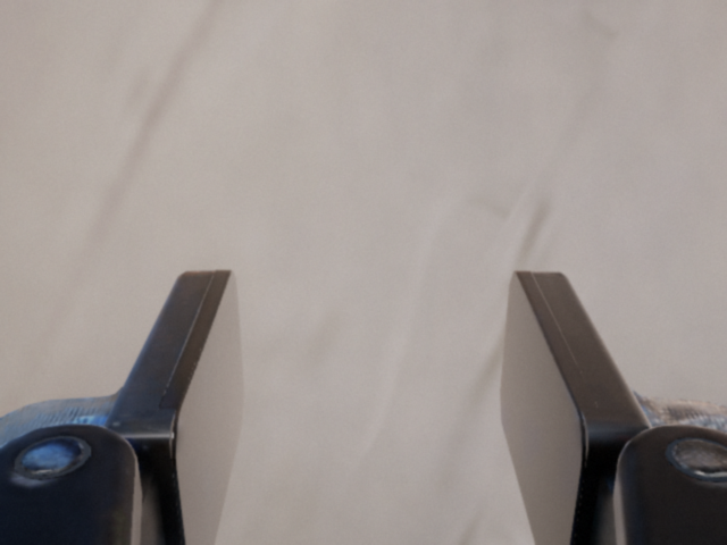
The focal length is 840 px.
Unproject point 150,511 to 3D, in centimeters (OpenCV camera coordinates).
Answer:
(-1.8, 2.0, 6.9)

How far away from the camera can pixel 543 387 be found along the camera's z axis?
8.6 cm

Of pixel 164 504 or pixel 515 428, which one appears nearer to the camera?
pixel 164 504

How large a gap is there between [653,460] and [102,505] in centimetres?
4.0

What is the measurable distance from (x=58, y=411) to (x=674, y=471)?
0.054 m

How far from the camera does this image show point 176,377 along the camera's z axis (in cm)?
7.8

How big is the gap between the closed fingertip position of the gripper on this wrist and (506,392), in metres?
0.019

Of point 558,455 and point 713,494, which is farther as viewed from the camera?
point 558,455

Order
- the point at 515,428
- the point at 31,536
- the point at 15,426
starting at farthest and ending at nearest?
the point at 515,428
the point at 15,426
the point at 31,536

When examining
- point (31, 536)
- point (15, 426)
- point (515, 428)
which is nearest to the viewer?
point (31, 536)

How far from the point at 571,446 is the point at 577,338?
14mm

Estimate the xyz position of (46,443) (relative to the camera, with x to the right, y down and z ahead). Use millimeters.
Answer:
(-24, 13, 64)

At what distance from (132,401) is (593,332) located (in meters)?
0.047

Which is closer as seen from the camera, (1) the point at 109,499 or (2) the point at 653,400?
(1) the point at 109,499

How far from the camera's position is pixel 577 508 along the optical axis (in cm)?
7.3

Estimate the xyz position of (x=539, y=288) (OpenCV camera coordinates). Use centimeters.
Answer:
(2.0, 0.2, 9.7)

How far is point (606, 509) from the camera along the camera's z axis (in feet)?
0.230

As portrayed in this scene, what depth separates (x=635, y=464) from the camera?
63 mm

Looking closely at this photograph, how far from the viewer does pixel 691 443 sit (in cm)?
6.4

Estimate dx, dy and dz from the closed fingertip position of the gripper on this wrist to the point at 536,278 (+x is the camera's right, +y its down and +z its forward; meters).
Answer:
(0.020, -0.007, -0.010)

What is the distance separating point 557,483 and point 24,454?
0.048 metres

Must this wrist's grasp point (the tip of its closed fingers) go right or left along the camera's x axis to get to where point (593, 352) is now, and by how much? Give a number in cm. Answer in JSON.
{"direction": "right", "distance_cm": 2.2}

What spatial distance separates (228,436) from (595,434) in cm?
4.5

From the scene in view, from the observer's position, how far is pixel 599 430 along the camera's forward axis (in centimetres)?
7.1

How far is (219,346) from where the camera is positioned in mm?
93

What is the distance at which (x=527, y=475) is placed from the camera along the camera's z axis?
0.308 feet
